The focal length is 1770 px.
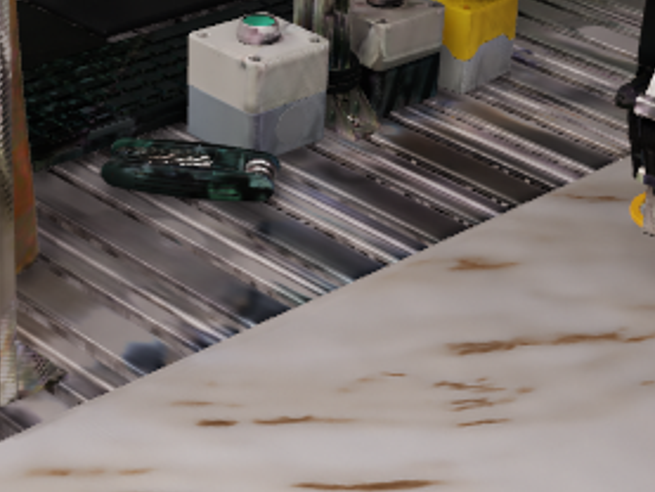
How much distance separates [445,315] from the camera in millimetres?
1034

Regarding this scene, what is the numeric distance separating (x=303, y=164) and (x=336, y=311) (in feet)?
0.65

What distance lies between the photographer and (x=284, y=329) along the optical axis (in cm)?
101.1

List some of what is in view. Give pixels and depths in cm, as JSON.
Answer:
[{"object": "grey box", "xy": [277, 105], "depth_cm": 119.4}]

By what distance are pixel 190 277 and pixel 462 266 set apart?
167 mm

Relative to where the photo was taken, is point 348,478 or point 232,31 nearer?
point 348,478

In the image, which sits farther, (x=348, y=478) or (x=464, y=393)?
(x=464, y=393)

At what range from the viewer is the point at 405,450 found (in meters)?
0.91

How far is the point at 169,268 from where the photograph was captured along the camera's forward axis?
1.07m

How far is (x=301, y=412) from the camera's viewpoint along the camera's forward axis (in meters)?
0.94

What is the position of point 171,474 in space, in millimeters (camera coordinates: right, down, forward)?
(-78, 114, 884)

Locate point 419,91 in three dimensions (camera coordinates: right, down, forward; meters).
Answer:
(0.068, -0.114, 1.301)

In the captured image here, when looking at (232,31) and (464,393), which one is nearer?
(464,393)

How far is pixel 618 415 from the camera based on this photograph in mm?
950

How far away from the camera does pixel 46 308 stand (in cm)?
102.1

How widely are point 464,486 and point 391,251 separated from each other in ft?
0.81

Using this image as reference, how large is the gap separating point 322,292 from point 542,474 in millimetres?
213

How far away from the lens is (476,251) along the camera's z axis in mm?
1106
